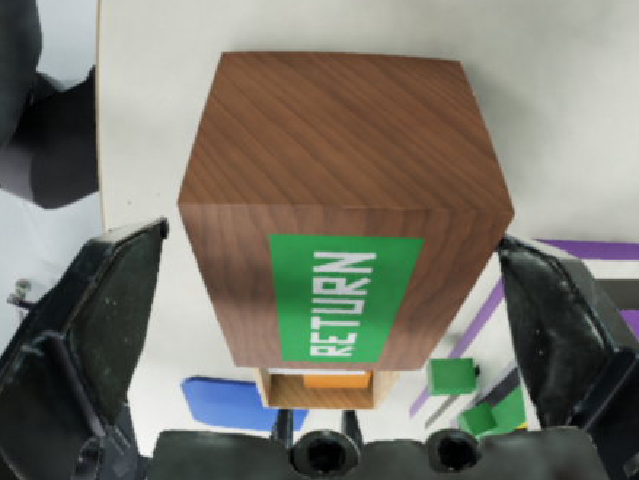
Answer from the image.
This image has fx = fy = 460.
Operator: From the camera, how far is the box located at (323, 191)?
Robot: 8.7 centimetres
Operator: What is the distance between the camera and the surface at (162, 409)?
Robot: 40.1 centimetres
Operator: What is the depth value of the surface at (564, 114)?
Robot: 13.5 centimetres
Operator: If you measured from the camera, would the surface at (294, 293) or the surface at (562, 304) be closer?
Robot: the surface at (562, 304)
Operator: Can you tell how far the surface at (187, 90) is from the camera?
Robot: 13.2 centimetres
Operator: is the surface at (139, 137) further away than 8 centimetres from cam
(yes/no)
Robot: yes
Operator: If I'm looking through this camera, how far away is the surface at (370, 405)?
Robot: 22.6 centimetres
